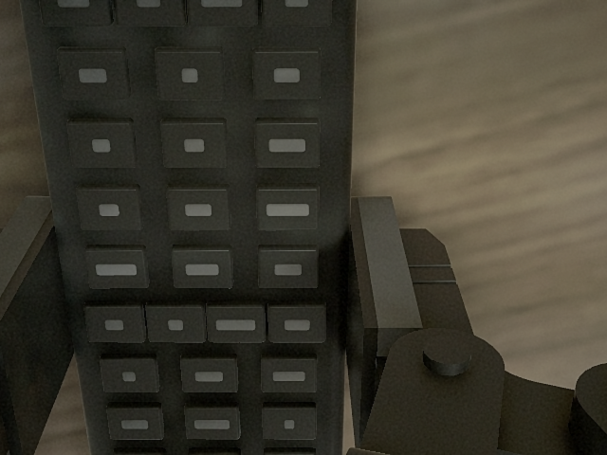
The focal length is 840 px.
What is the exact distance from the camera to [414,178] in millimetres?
139

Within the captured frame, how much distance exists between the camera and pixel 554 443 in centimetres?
8.4

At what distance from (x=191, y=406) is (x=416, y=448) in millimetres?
59

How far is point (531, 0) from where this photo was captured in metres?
0.125

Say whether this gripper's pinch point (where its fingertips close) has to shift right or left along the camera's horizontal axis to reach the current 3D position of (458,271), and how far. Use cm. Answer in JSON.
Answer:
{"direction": "right", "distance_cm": 4.1}

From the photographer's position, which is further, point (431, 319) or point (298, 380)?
point (298, 380)

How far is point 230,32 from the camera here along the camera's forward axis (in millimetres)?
102

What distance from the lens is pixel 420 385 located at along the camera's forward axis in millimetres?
84

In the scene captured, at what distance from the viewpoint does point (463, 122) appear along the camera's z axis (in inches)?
5.29

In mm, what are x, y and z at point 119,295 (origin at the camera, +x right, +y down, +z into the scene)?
(-26, 10, 119)

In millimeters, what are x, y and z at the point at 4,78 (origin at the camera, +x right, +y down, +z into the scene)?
(-47, -23, 130)

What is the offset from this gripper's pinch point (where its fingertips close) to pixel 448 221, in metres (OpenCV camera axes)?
(0.039, -0.007, 0.015)

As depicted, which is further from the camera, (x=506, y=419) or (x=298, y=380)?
(x=298, y=380)

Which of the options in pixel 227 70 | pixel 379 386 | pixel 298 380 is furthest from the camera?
pixel 298 380

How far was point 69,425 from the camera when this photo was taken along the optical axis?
0.536ft

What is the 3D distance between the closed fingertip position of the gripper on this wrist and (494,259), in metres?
0.051

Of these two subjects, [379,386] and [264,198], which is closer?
[379,386]

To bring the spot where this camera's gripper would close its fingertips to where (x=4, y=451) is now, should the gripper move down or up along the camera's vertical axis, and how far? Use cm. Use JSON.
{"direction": "down", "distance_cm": 2.1}

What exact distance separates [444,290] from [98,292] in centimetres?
4.9

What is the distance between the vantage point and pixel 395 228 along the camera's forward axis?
0.115 m

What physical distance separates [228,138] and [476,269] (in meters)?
0.059

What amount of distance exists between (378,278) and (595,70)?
54mm

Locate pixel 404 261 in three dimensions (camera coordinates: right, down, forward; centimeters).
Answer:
(1.3, 0.4, 10.7)

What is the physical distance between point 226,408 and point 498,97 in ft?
0.211

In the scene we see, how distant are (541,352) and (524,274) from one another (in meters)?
0.018

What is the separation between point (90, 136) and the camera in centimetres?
10.6

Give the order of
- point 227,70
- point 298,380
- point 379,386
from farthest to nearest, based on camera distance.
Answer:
1. point 298,380
2. point 227,70
3. point 379,386
